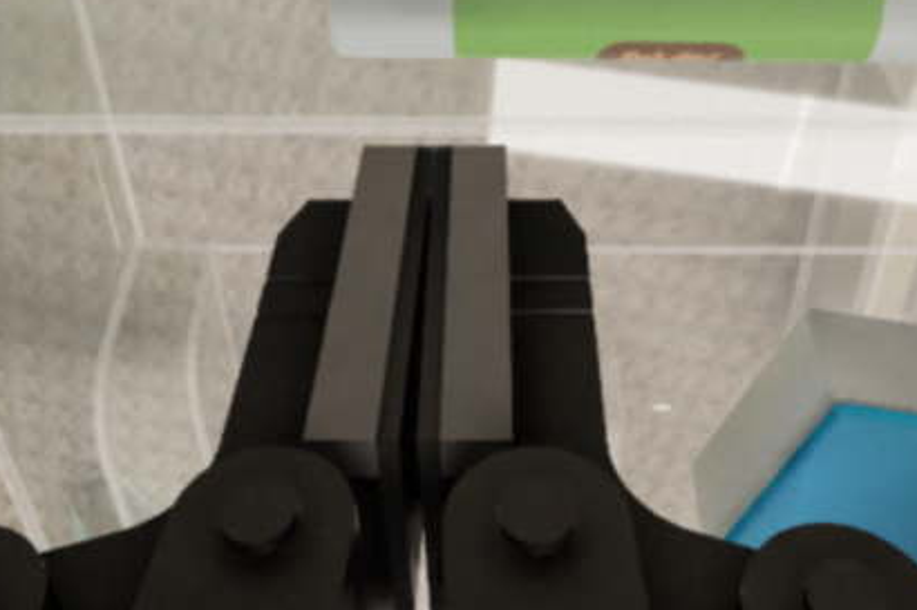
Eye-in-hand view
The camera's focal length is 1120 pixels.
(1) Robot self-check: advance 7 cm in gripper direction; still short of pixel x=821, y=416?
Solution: No.
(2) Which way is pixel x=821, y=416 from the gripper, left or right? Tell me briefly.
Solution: Pixel x=821, y=416? right.
